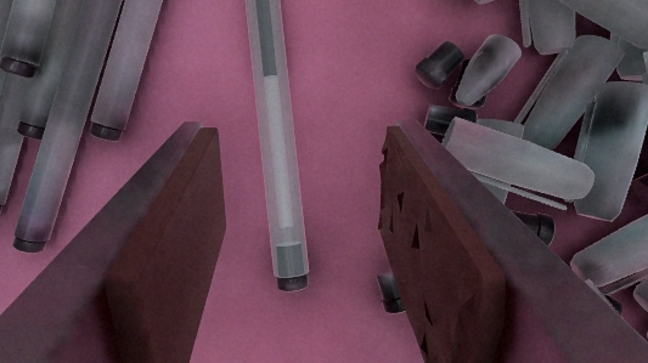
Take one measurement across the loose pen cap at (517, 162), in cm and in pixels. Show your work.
Real span ≈ 1.0 cm
Edge pixels: (510, 184), (525, 140)
Span in the image = √((525 − 510)² + (184 − 140)²) = 46 px
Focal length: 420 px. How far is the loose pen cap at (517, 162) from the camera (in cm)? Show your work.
Depth = focal length × real span / span in the image = 420 × 1.0 / 46 = 9.1 cm
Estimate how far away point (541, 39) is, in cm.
10.3
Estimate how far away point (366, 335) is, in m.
0.116
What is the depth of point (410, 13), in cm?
11.5
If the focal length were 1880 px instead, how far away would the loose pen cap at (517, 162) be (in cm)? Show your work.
Depth = focal length × real span / span in the image = 1880 × 1.0 / 46 = 40.9 cm
